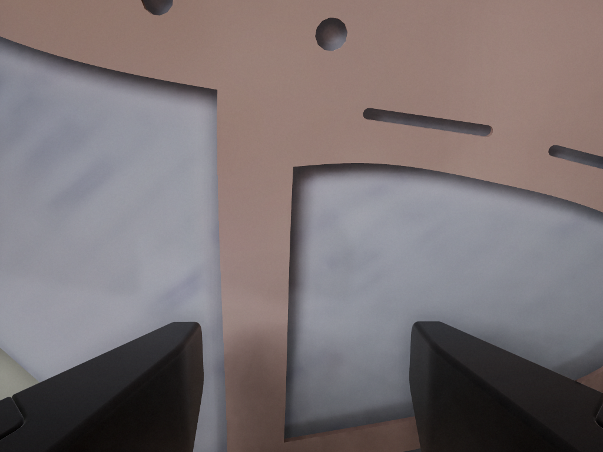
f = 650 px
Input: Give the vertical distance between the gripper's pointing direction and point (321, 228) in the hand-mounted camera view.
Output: 1.6 cm up
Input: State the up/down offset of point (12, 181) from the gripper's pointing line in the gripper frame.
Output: 2.4 cm up
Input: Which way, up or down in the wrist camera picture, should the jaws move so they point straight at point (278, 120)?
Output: Up
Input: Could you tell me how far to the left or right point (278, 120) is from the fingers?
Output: 0.4 cm left
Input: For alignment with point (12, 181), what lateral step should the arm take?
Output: 4.7 cm left
